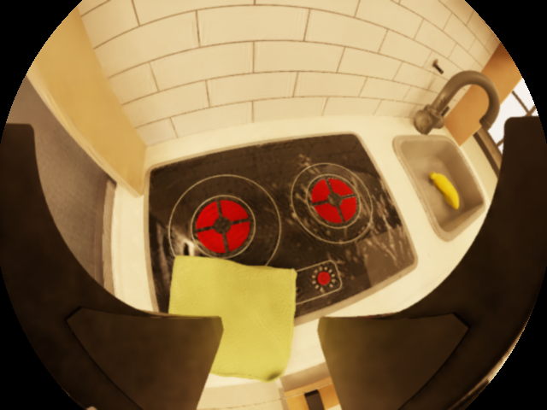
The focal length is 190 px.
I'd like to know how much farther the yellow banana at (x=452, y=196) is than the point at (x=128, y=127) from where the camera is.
About 119 millimeters.
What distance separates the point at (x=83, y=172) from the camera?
About 210 millimeters.
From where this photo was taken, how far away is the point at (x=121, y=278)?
About 144 millimeters.
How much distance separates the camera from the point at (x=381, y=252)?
About 172 millimeters.
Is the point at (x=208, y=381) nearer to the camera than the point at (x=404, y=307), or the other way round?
The point at (x=208, y=381).
